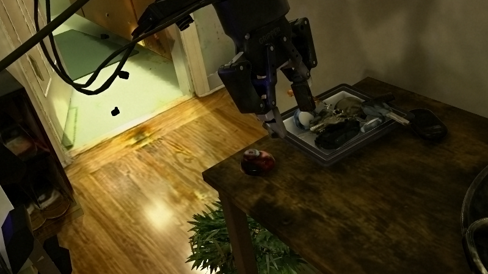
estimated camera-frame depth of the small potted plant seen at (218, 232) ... 1.009 m
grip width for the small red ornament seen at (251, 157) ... 0.045 m
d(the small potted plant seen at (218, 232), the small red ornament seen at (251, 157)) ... 0.433 m
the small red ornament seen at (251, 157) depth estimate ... 0.612 m
